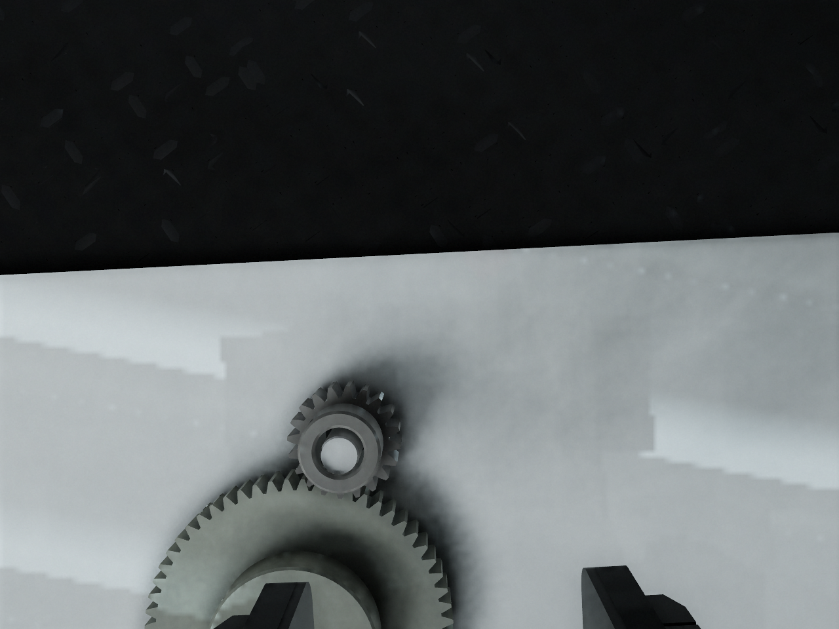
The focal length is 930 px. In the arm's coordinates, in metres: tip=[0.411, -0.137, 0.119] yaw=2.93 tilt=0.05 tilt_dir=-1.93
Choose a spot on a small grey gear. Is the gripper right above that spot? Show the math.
Small grey gear: pixel (323, 419)
Spot straight below the gripper: (443, 547)
Offset right in the picture ≈ -0.021 m
Offset up in the picture ≈ 0.031 m
Picture right, in the arm's axes = (cos(yaw), sin(yaw)) = (cos(2.93), sin(2.93)) = (-0.978, 0.210)
Picture up, in the arm's axes = (-sin(yaw), cos(yaw)) = (-0.210, -0.978)
Move = offset right · picture right + offset up · picture up = -0.021 · (-0.978, 0.210) + 0.031 · (-0.210, -0.978) = (0.014, -0.035) m
Goal = tip + move = (0.411, -0.137) + (0.014, -0.035) = (0.425, -0.172) m
Distance to move = √(0.014² + (-0.035)²) = 0.038 m
Lined up (within 0.02 m)? 0.038 ≥ 0.02, so no
